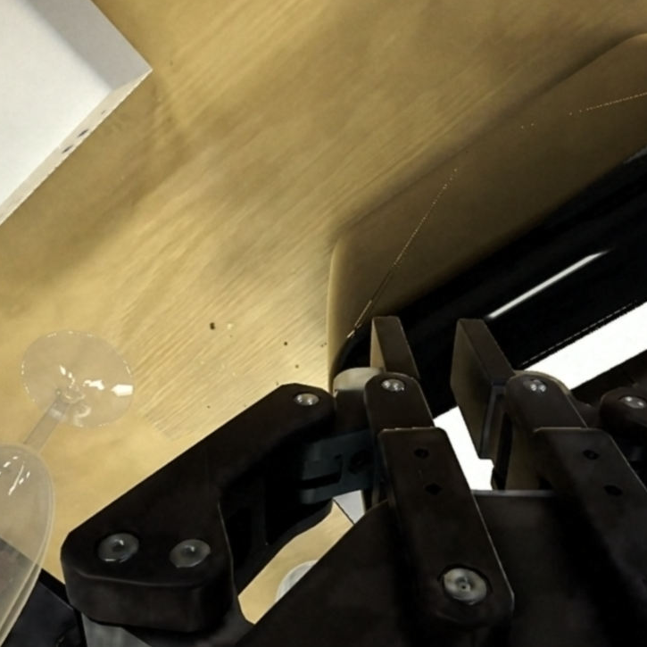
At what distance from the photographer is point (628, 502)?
0.088 metres

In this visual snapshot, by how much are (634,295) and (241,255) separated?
0.252 m

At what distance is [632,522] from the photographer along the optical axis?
0.084 metres

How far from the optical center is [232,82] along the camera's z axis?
353 millimetres

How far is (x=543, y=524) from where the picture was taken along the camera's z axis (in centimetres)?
9.4

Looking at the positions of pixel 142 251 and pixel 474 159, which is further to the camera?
pixel 142 251

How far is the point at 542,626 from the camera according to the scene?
0.076 metres

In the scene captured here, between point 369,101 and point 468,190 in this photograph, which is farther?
point 369,101

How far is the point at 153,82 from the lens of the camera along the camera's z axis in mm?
354

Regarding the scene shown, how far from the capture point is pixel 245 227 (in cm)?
39.0

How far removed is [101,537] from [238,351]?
0.345 m

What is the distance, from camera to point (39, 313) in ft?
1.378

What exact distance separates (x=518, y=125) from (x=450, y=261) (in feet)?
0.415

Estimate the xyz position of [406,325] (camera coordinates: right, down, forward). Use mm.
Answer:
(31, 1, 230)

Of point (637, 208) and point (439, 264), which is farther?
point (439, 264)

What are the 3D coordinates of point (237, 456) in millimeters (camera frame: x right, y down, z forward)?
(-14, 22, 104)

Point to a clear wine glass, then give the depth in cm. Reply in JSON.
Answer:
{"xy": [96, 374], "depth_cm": 42.9}

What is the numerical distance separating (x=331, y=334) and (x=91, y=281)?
0.688ft
